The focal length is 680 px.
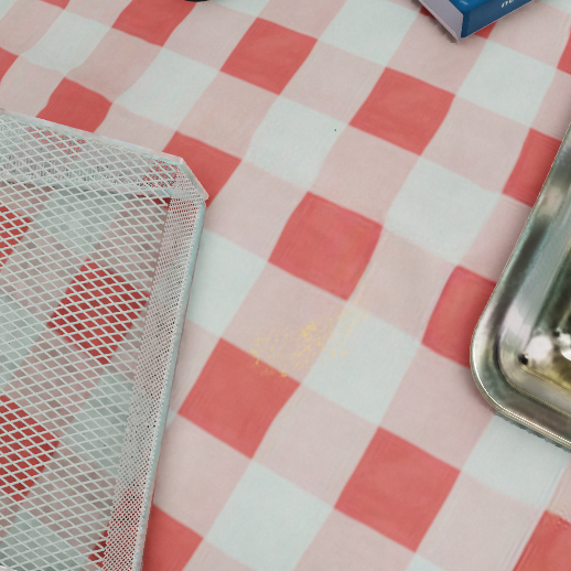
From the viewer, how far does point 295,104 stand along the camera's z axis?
13.30 inches

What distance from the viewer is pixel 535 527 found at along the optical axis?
26.4 centimetres

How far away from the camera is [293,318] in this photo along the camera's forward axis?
0.306 m

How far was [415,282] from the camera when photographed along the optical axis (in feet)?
0.992

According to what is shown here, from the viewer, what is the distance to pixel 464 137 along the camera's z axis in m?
0.320

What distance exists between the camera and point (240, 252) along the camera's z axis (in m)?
0.318

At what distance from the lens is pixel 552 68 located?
324 mm

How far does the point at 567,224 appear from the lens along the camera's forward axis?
28.9 centimetres

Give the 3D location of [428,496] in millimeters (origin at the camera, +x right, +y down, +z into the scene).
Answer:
(60, 91, 275)

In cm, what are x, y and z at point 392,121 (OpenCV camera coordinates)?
(5.4, -8.1, 32.7)

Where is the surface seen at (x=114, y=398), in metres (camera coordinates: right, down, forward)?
(-0.080, 0.053, 0.306)

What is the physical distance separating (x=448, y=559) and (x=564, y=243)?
150mm

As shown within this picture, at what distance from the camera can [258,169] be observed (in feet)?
1.082
